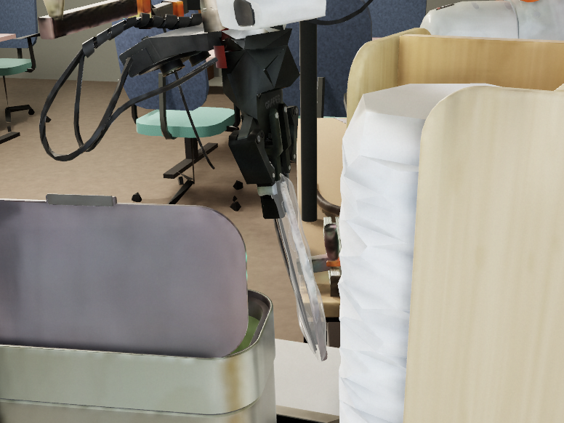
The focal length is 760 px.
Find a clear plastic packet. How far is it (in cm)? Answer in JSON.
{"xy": [287, 220], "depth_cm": 74.6}
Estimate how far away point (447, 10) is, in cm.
108.9
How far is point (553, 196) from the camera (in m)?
0.261
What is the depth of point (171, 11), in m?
1.292
